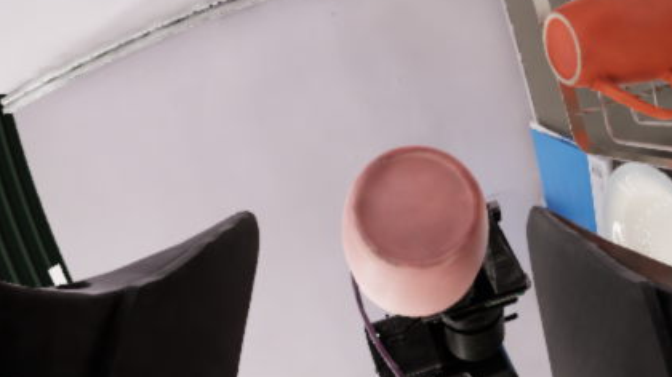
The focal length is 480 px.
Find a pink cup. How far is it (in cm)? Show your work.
Position in the image: (434, 253)
Opposite edges: (342, 230), (487, 230)
Span in the image = 487 - 342 = 145 px
Actual span ≈ 5.8 cm
Depth = focal length * actual span / span in the image = 480 * 5.8 / 145 = 19.2 cm
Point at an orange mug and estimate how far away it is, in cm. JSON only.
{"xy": [612, 58], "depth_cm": 30.8}
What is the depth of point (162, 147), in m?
0.774
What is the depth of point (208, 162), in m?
0.790
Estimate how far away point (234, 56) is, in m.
0.761
